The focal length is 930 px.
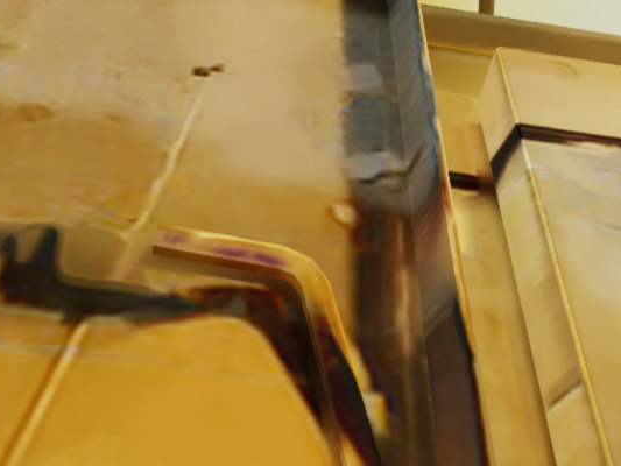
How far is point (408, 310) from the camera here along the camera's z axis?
244 millimetres

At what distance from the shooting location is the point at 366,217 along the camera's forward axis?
269 millimetres

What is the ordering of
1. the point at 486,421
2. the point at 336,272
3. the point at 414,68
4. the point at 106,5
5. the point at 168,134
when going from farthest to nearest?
the point at 106,5 > the point at 414,68 > the point at 168,134 > the point at 336,272 > the point at 486,421

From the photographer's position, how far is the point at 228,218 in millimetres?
258

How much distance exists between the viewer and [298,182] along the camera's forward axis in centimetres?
27.5

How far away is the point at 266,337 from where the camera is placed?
0.229 m

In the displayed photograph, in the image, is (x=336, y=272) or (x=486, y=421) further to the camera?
(x=336, y=272)

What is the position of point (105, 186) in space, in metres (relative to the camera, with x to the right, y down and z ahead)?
(-0.057, -0.013, 0.259)

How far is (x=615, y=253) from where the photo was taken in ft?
0.971

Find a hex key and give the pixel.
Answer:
(183,245)

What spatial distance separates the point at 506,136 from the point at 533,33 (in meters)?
0.103

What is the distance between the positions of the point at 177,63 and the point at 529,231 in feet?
0.427

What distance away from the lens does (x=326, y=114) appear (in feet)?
0.995

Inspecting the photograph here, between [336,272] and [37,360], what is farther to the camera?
[336,272]

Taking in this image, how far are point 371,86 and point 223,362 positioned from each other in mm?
135

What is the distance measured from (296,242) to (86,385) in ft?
0.241

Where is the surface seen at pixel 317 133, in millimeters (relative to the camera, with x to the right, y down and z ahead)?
(2, -32, 295)

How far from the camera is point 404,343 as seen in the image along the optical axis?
0.236 meters
